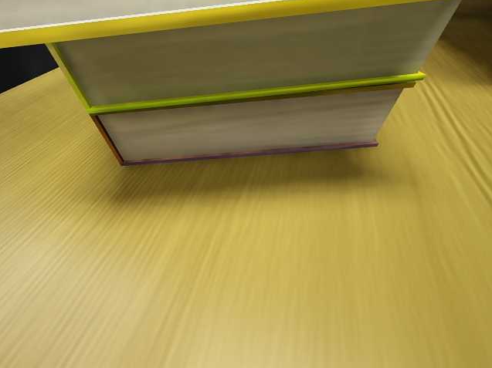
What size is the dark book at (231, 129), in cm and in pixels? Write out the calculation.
Actual span: about 16.7 cm
Opposite edges: (106, 142), (388, 114)
Apparent span = sqrt((388 - 106)^2 + (142 - 114)^2) = 283 px
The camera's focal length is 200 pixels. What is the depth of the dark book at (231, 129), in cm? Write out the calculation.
Distance from the camera = focal length * actual span / apparent span = 200 * 16.7 / 283 = 11.8 cm
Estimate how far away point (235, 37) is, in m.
0.086
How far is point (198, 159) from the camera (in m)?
0.134
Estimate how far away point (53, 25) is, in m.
0.040
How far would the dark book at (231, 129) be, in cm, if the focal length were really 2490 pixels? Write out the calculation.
Distance from the camera = focal length * actual span / apparent span = 2490 * 16.7 / 283 = 146.9 cm
